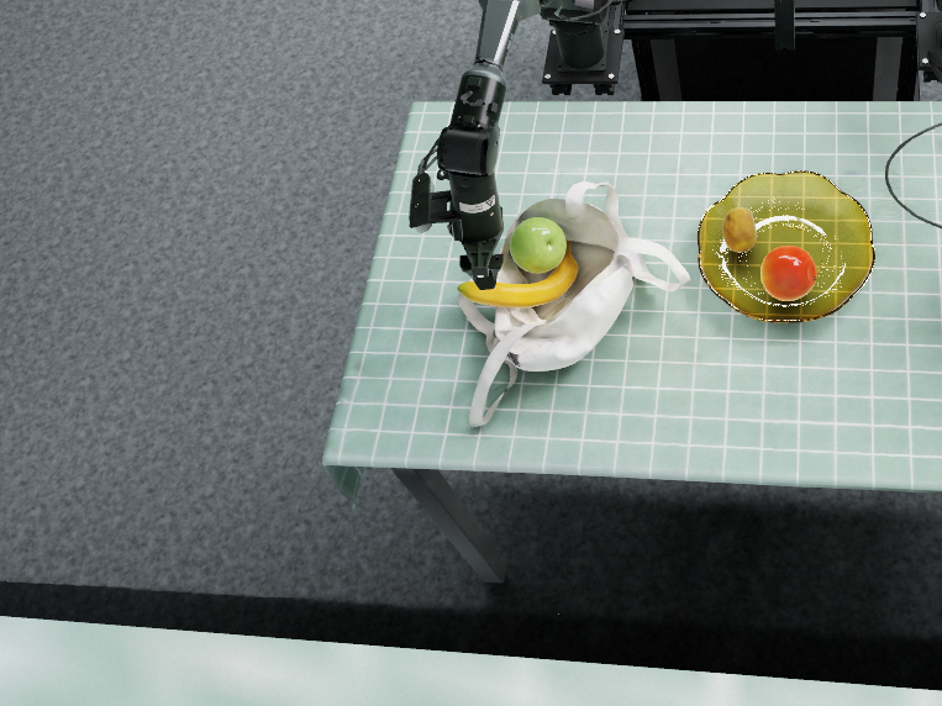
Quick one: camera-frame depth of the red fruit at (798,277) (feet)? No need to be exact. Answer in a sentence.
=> Measured from the camera, the red fruit at (798,277) is 5 ft away.
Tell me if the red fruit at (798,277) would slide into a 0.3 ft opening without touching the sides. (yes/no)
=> Yes.
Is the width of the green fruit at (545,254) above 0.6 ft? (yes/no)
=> No.
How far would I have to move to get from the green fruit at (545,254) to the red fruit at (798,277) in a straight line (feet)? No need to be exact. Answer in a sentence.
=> Between the green fruit at (545,254) and the red fruit at (798,277), the distance is 1 ft.
